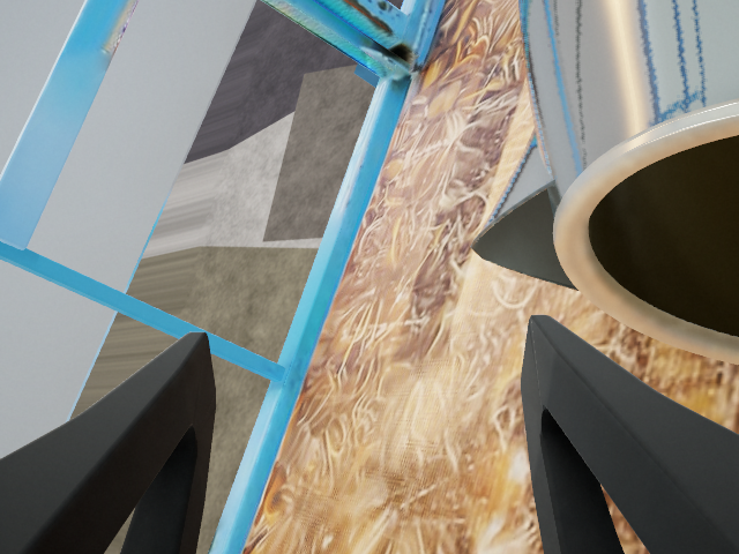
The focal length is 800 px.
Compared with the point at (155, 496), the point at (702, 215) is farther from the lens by 0.098 metres.
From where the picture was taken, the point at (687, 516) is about 0.066 metres away.
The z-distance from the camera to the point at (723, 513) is 0.063 metres.
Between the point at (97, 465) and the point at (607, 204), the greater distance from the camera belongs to the point at (607, 204).
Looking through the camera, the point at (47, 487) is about 0.072 metres away.
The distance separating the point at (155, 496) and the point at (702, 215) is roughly 0.158 metres.
